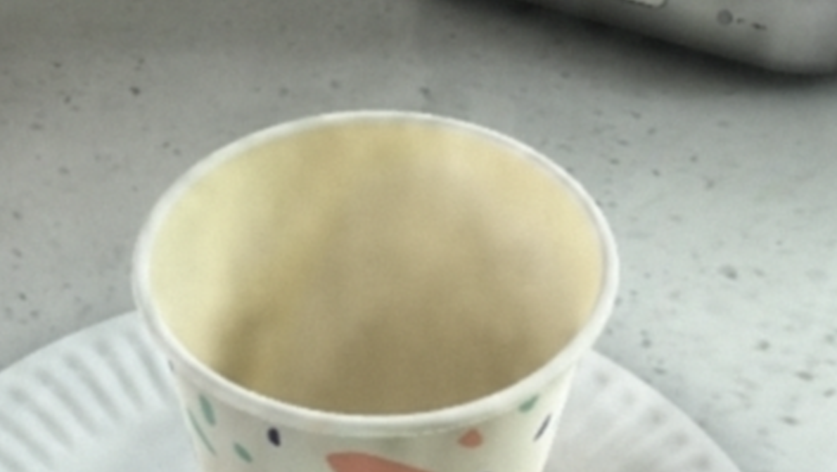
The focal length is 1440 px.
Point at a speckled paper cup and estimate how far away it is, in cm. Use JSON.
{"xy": [333, 359], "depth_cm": 33.5}
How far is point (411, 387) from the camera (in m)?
0.34
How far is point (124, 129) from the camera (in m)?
0.49
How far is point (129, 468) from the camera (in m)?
0.38
